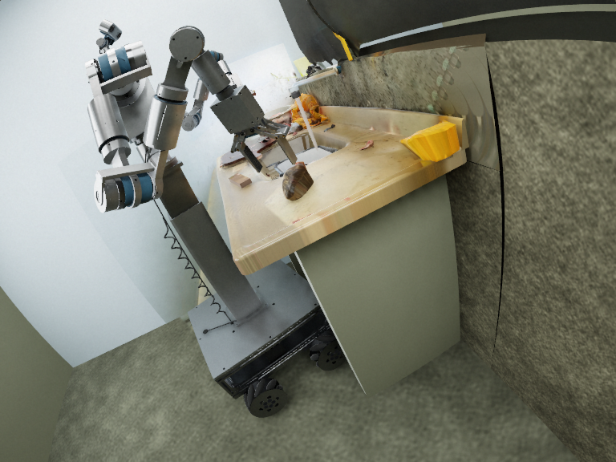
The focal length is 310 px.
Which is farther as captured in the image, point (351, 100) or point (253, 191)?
point (351, 100)

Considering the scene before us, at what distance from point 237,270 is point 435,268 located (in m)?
0.770

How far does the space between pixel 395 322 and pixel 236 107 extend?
80.2 centimetres

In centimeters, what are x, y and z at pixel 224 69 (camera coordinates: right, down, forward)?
(-36.4, -70.9, 119.4)

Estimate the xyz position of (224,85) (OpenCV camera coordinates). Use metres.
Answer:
(-0.164, -0.285, 0.542)

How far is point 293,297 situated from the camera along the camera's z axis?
4.403 feet

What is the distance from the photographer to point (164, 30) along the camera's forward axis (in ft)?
4.429

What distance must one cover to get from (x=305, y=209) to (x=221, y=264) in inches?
25.53

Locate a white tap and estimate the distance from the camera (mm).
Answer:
(312, 79), 1081 mm

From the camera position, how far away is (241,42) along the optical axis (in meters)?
1.521

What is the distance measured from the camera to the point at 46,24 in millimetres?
1054

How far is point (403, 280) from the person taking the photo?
0.895 m

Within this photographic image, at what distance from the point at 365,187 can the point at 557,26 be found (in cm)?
51.5

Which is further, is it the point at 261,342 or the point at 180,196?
the point at 261,342

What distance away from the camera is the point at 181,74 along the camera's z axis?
18.97 inches

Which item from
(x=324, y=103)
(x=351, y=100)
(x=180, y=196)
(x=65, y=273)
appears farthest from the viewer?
(x=65, y=273)

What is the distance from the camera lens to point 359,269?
2.703ft

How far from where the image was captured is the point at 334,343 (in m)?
1.229

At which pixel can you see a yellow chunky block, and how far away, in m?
(431, 139), 0.633 m
